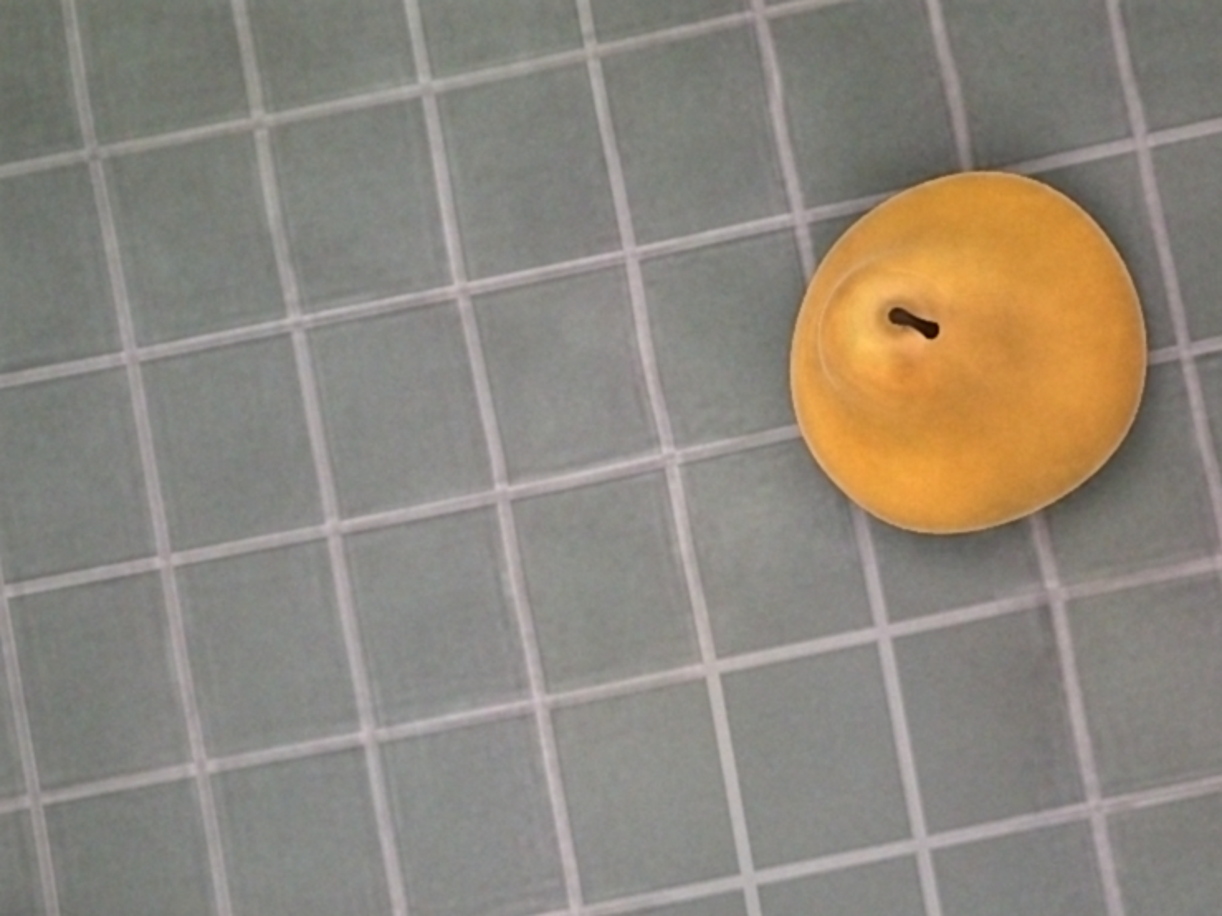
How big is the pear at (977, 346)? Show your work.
Actual size ≈ 7.8 cm
Edge pixels: (802, 434), (1127, 272)
Size in pixels = sqrt((1127 - 802)^2 + (434 - 272)^2) = 363 px
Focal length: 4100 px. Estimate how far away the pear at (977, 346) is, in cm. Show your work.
Depth = focal length * actual size / size in pixels = 4100 * 7.8 / 363 = 88.1 cm
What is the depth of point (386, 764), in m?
0.927
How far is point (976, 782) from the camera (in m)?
0.912
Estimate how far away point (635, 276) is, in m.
0.933
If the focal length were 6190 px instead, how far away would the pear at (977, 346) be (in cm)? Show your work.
Depth = focal length * actual size / size in pixels = 6190 * 7.8 / 363 = 133.0 cm
